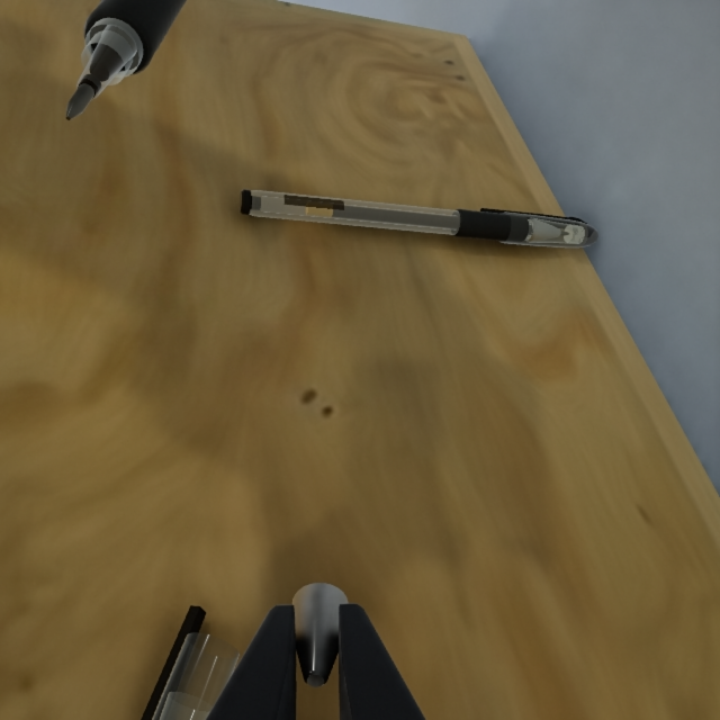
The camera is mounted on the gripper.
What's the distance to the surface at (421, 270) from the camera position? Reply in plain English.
From the viewpoint of this photo, the surface at (421, 270) is 27.1cm away.

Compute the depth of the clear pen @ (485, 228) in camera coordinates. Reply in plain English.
The distance between the camera and the clear pen @ (485, 228) comes out to 28.4cm.

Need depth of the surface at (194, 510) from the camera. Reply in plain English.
The surface at (194, 510) is at a depth of 18.6cm.

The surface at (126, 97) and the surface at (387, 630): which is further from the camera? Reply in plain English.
Out of the surface at (126, 97) and the surface at (387, 630), the one further from the camera is the surface at (126, 97).

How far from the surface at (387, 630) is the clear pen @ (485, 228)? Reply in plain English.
The distance of the clear pen @ (485, 228) from the surface at (387, 630) is about 16.4cm.

